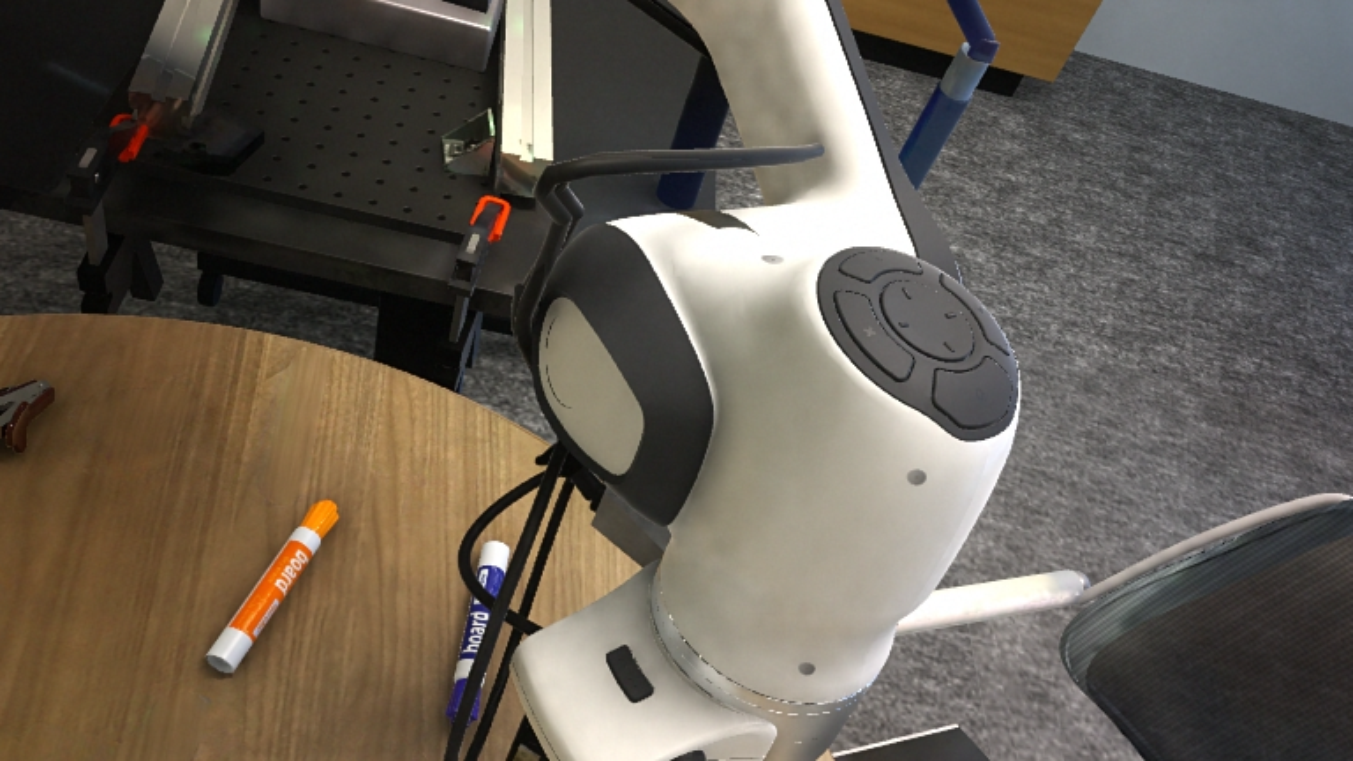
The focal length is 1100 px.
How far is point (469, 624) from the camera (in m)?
0.659
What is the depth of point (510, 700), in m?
0.650
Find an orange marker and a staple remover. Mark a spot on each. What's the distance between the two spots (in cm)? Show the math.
Orange marker: pixel (282, 564), depth ≈ 64.9 cm
Staple remover: pixel (20, 398), depth ≈ 67.3 cm
Offset across the image ≈ 19.5 cm
Depth offset = 67.3 - 64.9 = 2.4 cm
Straight-line distance = √(offset across the image² + depth offset²) = √(19.5² + 2.4²) = 19.6 cm
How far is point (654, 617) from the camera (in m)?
0.390
